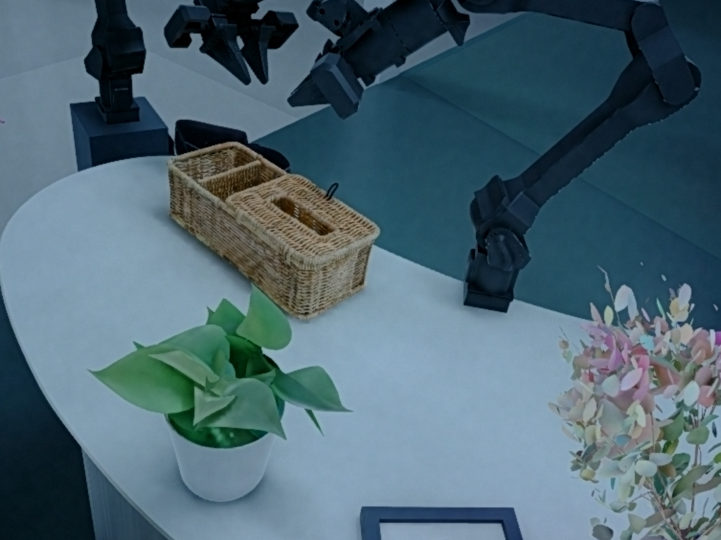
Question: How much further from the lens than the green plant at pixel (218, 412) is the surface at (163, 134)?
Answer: around 0.709 m

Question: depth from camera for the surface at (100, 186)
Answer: around 1.083 m

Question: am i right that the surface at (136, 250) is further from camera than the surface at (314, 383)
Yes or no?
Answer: yes

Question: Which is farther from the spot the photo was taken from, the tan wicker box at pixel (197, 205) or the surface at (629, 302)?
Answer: the tan wicker box at pixel (197, 205)

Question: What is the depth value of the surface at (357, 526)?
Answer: around 0.672 m

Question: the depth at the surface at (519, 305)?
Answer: around 0.987 m

